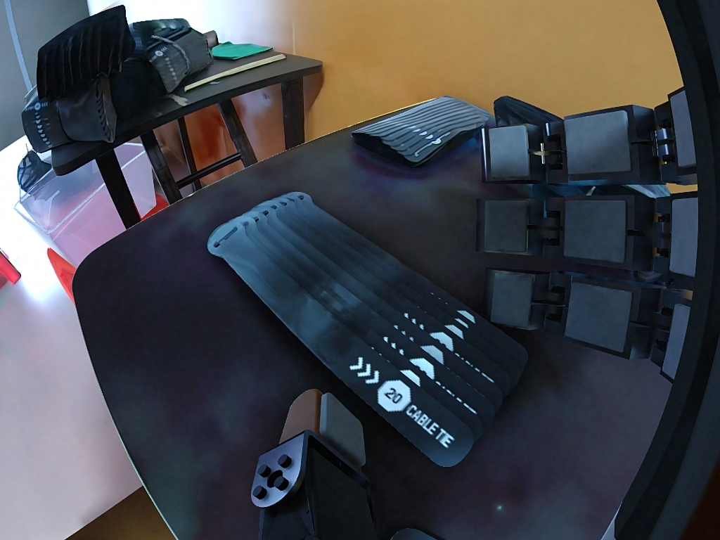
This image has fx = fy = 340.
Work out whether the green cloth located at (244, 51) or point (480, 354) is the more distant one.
the green cloth located at (244, 51)
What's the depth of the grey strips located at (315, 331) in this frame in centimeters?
~16 cm
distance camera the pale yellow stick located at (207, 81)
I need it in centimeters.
~47 cm
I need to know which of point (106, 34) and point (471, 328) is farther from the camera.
point (106, 34)
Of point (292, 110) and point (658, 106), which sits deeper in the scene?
point (292, 110)
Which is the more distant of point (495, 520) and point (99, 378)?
point (99, 378)
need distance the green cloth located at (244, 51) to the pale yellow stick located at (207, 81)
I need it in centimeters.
~22 cm
